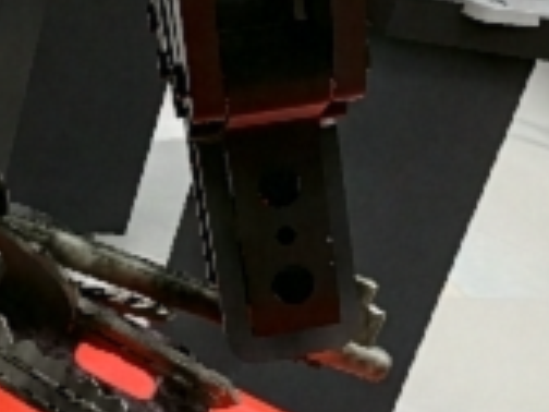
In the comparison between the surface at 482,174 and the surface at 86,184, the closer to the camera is the surface at 482,174.
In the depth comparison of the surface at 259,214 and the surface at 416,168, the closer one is the surface at 259,214.
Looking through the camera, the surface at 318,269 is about 21.3 cm away.
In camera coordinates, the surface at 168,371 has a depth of 21.7 cm.
